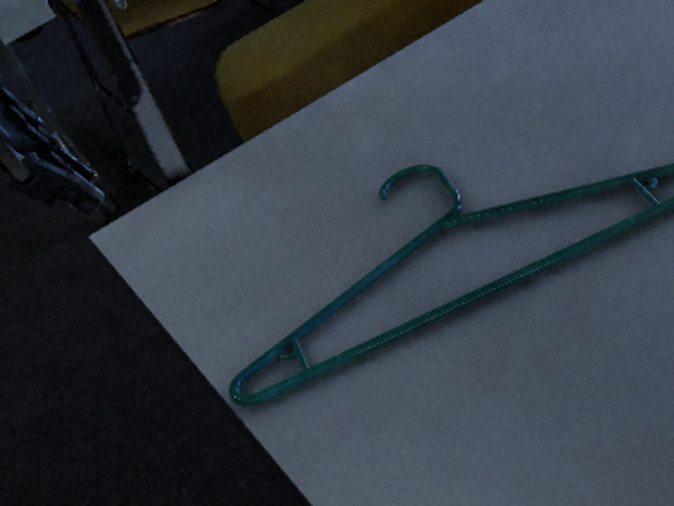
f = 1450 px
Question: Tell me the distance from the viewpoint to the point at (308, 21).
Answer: approx. 1.70m

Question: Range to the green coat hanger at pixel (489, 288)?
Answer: approx. 1.09m

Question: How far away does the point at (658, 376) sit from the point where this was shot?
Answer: approx. 0.95m

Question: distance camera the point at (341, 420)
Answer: approx. 1.04m

